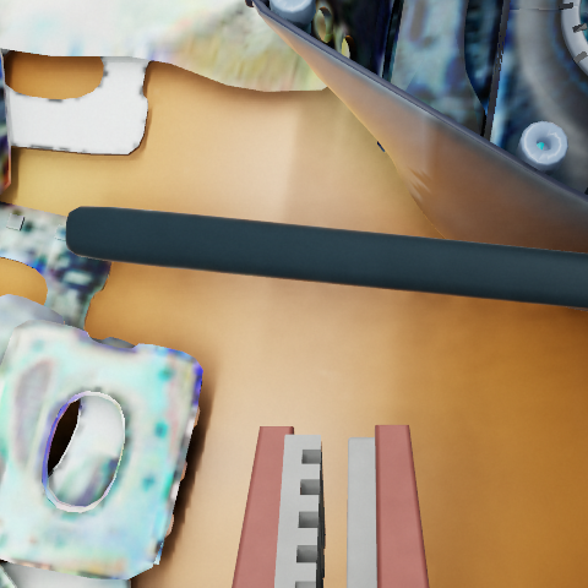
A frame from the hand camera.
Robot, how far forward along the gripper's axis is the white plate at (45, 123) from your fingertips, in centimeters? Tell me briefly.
Around 13.4 cm forward.
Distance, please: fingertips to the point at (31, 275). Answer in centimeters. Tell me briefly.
Something like 14.3 cm.
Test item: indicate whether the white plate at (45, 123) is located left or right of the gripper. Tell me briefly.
Left for the white plate at (45, 123).
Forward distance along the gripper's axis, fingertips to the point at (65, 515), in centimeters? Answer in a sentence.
The point at (65, 515) is 4.9 cm ahead.
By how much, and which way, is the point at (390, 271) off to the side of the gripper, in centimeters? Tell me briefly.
Roughly 0.9 cm to the right.
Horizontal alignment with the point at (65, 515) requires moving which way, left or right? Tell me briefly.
Going by the photo, left.
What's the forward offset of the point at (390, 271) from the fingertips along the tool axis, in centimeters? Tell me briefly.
7.3 cm forward.
